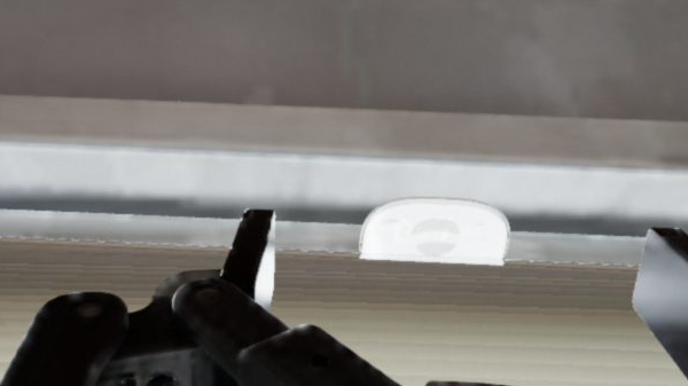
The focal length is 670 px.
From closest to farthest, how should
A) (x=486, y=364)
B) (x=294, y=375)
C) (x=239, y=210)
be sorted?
(x=294, y=375), (x=486, y=364), (x=239, y=210)

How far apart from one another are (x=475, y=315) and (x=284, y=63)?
17.0cm

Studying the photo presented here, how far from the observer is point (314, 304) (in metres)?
0.239

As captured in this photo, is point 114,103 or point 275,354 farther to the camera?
point 114,103

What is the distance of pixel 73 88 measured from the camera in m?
0.327

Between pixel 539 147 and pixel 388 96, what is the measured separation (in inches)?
3.75

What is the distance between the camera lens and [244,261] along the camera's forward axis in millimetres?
130

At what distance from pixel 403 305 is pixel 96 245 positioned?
4.61 inches

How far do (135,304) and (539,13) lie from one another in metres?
0.267

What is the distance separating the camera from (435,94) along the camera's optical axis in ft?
1.087

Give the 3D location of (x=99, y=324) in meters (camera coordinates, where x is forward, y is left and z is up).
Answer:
(0.103, 0.038, -0.021)

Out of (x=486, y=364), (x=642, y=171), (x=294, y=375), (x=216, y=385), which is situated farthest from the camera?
(x=642, y=171)

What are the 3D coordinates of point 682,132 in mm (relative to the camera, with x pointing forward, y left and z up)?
(263, -130, 23)

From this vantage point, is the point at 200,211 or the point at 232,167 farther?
the point at 200,211

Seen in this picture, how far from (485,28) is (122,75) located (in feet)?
0.637

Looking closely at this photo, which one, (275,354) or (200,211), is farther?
(200,211)

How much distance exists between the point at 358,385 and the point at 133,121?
198 millimetres

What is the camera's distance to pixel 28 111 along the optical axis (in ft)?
0.852

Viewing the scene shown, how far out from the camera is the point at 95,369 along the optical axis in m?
0.097

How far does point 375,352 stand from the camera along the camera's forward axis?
0.234 m

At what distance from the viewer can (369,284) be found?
0.244m

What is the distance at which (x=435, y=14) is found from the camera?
37.0cm

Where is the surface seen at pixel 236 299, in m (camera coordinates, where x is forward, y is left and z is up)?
(0.112, 0.018, -0.018)
